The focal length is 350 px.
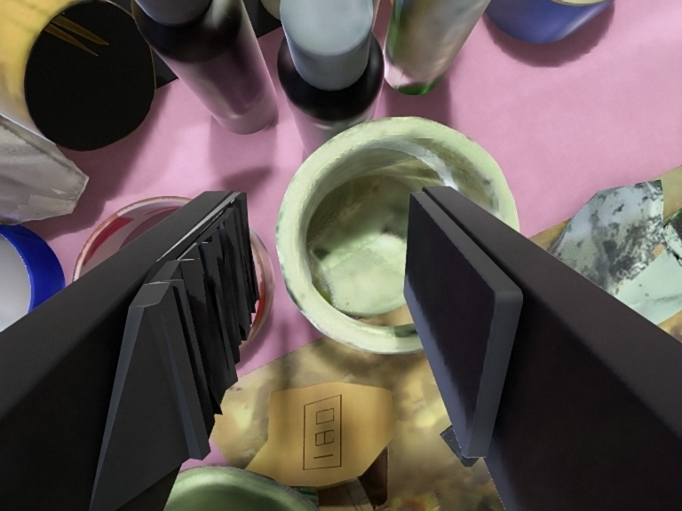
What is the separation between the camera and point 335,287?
17.2 cm

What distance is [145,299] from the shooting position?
1.51 inches

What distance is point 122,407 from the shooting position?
1.35 inches

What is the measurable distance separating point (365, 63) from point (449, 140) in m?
0.03

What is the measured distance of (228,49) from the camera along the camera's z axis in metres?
0.11

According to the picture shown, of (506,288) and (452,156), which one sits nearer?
(506,288)

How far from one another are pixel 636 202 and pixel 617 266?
0.102ft

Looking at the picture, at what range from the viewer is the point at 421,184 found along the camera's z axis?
0.505 feet

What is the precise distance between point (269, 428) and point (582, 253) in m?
0.17

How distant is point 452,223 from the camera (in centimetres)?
5.9

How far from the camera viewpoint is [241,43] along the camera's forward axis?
0.363ft

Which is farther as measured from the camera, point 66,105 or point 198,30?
point 66,105

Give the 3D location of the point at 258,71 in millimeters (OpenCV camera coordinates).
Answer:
(-31, -69, 132)

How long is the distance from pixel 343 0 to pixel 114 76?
144 millimetres

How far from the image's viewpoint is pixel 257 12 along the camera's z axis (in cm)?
17.1

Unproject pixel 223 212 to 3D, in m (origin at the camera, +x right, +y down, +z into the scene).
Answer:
(-0.022, -0.008, 0.065)
